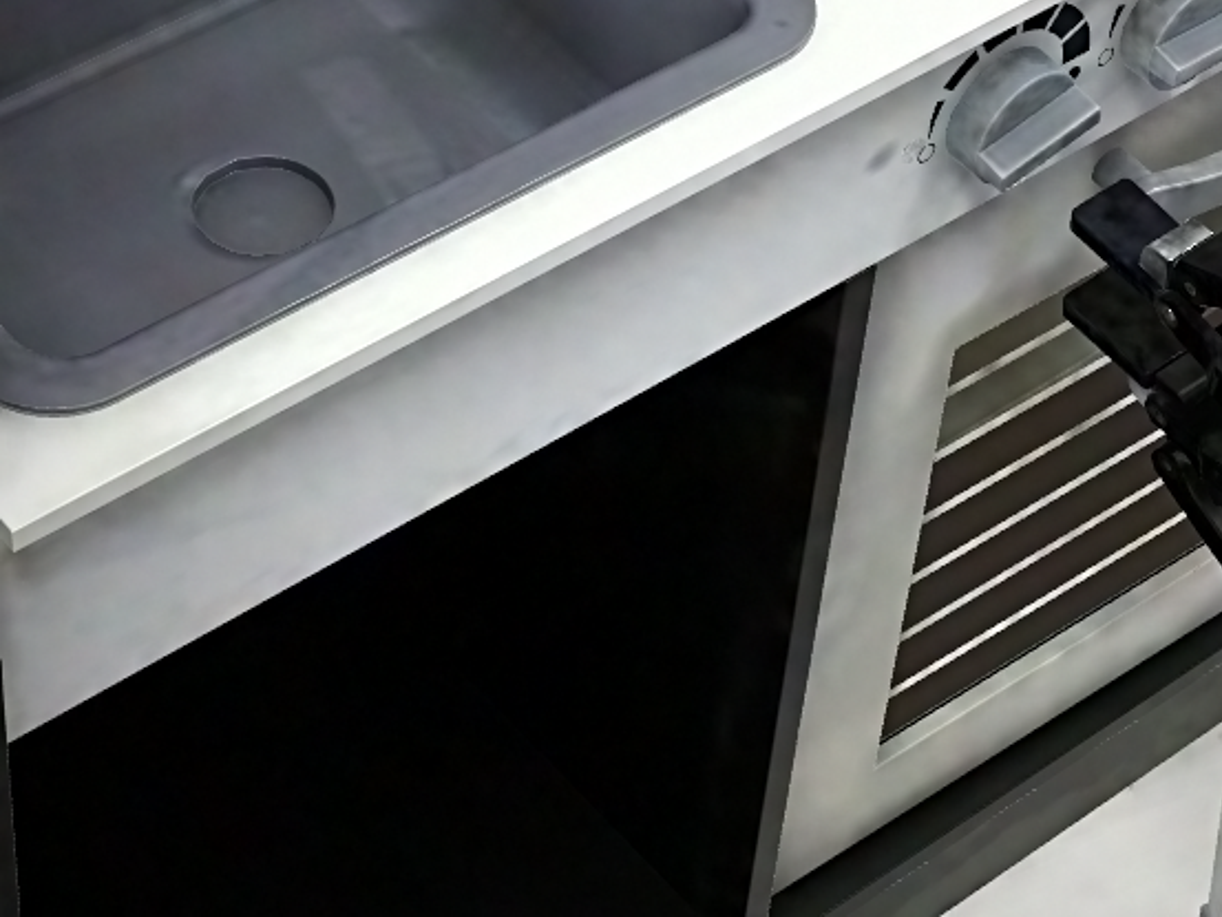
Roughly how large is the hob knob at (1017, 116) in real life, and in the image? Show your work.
Real size ≈ 4.0 cm
Endpoints: (963, 167), (1067, 72)
Size in pixels = √((1067 - 963)² + (167 - 72)²) = 141 px
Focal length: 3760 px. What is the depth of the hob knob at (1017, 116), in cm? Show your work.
Distance from the camera = focal length · real size / size in pixels = 3760 · 4.0 / 141 = 106.7 cm
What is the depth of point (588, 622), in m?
1.29
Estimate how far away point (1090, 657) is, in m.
1.39
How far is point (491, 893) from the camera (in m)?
1.32
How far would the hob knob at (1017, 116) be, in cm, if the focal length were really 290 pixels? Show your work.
Distance from the camera = focal length · real size / size in pixels = 290 · 4.0 / 141 = 8.2 cm
